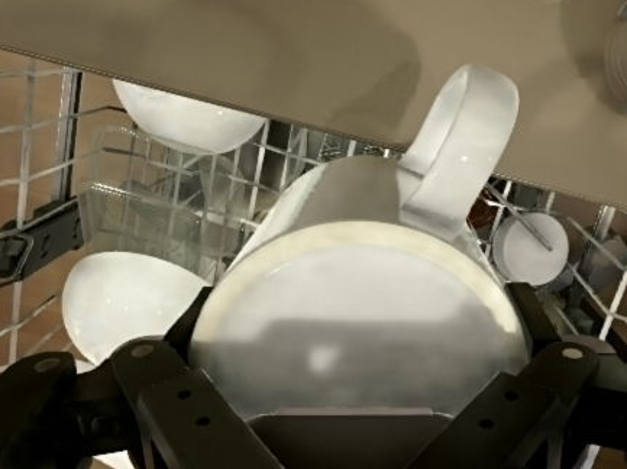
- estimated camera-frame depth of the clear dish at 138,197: 18.8 inches
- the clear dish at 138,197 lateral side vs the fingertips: Left
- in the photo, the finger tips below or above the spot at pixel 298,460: Above
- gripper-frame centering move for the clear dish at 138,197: 7.6 inches left; 1.7 inches down
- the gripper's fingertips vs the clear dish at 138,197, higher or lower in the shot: Lower
